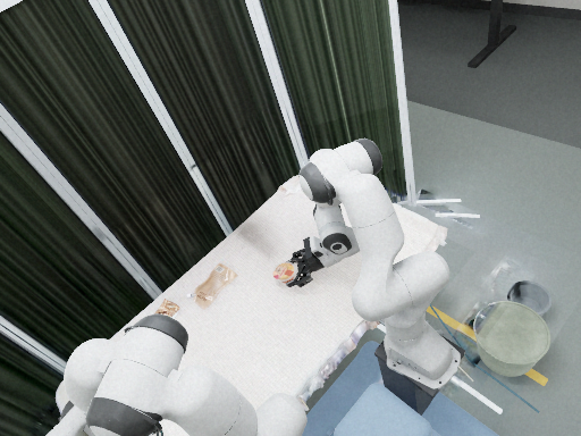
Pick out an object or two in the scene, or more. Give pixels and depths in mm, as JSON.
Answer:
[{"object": "pale green cylinder", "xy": [510, 352], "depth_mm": 1735}, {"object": "brown drink pouch", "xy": [225, 273], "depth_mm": 1657}]

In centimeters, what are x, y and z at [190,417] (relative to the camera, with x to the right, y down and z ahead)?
(-16.4, 32.5, 69.0)

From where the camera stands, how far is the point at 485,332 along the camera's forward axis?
1815 millimetres

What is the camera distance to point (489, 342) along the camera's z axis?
5.848ft

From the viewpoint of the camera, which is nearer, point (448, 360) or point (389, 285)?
point (389, 285)

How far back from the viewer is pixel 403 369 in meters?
1.245

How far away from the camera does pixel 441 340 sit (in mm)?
1206

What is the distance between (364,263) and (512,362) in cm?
108.9

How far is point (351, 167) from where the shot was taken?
101.7 centimetres

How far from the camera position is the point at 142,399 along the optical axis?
0.673m

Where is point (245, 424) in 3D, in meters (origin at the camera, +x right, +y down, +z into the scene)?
(-0.081, 0.372, 0.765)

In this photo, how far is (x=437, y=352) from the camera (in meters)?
1.183

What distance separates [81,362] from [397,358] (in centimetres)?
86.1

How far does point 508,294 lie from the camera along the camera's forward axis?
1986 mm

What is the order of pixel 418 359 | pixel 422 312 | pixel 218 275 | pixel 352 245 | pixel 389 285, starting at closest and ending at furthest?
pixel 389 285 → pixel 422 312 → pixel 418 359 → pixel 352 245 → pixel 218 275

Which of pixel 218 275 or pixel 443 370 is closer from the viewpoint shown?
pixel 443 370

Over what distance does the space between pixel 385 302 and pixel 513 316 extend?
3.698 ft

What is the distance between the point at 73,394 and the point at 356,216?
0.666 metres
